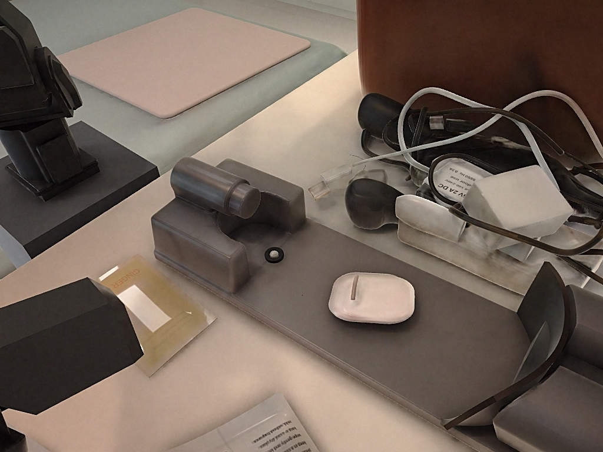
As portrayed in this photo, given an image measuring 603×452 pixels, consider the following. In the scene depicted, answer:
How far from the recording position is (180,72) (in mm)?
1443

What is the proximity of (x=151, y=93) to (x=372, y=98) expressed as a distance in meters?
1.063

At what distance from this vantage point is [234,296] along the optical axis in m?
0.325

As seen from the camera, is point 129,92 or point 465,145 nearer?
point 465,145

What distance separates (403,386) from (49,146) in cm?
34.9

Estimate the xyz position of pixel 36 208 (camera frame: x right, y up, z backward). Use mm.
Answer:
(-243, 16, -415)

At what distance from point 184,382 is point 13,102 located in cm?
25.3

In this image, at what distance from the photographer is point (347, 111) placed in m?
0.521

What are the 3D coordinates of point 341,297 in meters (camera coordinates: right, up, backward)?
(0.027, -0.048, -0.306)

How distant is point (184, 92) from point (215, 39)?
0.380m

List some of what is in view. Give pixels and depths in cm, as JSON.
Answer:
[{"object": "dark curved holder", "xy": [536, 302], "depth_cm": 28.4}, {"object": "small white case", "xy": [347, 295], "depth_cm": 30.5}]

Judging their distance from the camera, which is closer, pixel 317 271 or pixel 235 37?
pixel 317 271

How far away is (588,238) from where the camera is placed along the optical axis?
32.9cm

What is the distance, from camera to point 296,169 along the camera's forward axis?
1.462 ft

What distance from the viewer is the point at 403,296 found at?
0.302 m

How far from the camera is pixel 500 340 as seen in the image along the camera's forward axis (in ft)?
0.968

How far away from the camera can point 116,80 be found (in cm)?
141.4

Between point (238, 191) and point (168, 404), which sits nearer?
point (168, 404)
